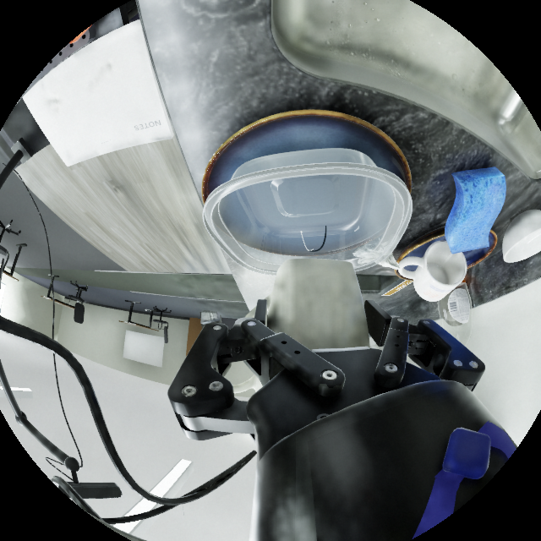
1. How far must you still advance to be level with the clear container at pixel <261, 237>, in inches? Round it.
I'd say 4in.
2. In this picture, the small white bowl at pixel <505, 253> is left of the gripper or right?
It's right for the small white bowl at pixel <505, 253>.
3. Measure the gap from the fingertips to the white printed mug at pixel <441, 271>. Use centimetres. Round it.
About 33cm straight-line.
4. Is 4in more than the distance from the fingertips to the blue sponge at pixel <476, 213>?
no
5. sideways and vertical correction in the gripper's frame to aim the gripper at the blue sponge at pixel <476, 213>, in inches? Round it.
The sideways and vertical offset from the gripper's axis to the blue sponge at pixel <476, 213> is 8in to the right and 4in up.
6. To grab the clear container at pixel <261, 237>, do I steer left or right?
Left, judging by the image.
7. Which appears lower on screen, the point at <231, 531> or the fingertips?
The point at <231, 531> is lower in the image.
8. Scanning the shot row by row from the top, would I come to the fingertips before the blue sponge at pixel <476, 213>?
No.
